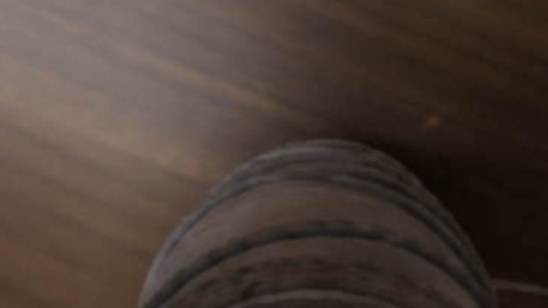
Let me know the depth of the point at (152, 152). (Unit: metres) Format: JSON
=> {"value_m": 0.200}
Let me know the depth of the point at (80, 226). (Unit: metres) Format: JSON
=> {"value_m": 0.203}
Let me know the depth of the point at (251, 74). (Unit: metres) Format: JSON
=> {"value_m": 0.197}
